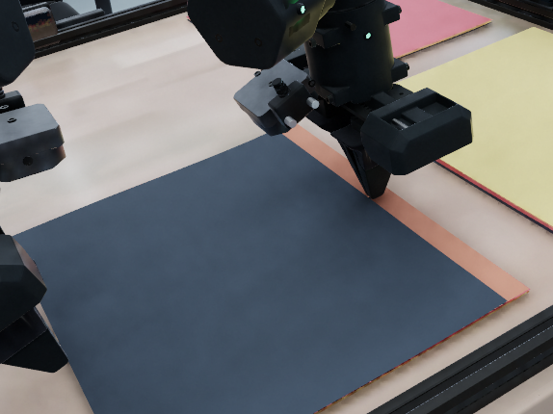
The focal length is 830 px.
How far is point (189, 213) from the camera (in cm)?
62.4
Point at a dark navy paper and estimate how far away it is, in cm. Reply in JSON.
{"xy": [215, 248], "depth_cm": 57.9}
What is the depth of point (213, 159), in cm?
69.2
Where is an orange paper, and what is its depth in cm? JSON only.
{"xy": [442, 239], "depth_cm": 55.7}
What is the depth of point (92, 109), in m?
0.82
